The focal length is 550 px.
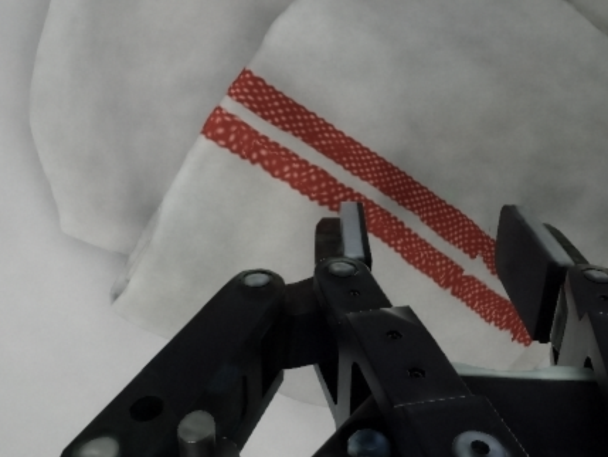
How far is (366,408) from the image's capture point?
86mm

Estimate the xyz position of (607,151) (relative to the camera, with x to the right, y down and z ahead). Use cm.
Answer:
(9.7, -2.5, 17.5)

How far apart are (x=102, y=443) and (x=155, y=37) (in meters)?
0.127

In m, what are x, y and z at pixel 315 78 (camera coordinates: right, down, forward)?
(0.003, -0.044, 0.159)

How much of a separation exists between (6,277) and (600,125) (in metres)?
0.238

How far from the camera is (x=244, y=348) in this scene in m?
0.099

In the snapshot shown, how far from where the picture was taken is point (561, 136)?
173 mm

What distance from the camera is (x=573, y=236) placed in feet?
0.629

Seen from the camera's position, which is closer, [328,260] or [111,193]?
[328,260]

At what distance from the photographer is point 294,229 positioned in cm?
19.0

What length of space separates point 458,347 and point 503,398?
120 mm

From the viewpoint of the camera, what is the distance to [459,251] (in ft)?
0.631

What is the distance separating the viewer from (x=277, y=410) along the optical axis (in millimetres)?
282

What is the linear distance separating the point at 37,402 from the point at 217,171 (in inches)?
7.22

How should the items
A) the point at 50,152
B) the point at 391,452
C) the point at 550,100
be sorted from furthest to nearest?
the point at 50,152
the point at 550,100
the point at 391,452

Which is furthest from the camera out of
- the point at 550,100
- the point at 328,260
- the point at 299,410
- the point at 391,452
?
the point at 299,410

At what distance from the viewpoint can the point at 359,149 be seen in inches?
7.06

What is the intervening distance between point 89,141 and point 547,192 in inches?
6.06

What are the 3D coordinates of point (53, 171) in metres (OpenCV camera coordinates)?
(-0.086, -0.020, 0.189)

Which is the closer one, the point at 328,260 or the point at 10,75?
the point at 328,260

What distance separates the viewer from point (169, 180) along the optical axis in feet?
0.656

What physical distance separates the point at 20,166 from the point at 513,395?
196mm

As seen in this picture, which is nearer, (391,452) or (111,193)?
(391,452)
